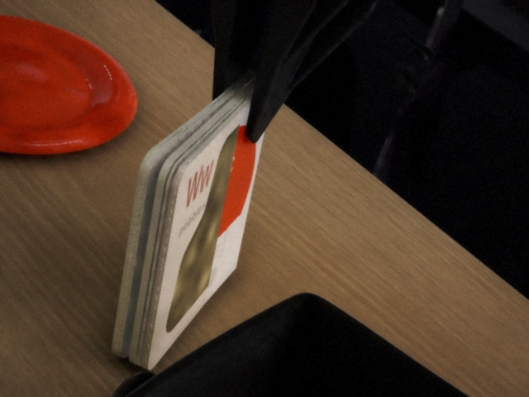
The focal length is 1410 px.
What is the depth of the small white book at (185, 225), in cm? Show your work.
Physical span ≈ 11.0 cm
Opposite edges: (157, 362), (212, 101)
Apparent span = √((212 - 157)² + (362 - 101)²) = 267 px
Depth = focal length · physical span / apparent span = 1410 · 11.0 / 267 = 58.1 cm
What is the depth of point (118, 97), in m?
0.735
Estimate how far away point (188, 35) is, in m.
0.839
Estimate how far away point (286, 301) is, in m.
0.521
